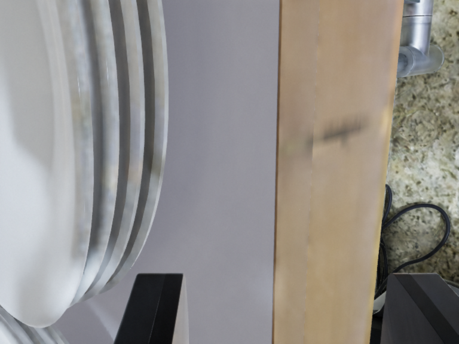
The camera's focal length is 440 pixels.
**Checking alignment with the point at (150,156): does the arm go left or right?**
left

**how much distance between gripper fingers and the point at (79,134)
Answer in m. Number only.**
0.064

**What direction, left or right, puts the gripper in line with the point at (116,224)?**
left

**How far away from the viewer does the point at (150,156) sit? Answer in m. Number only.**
0.127

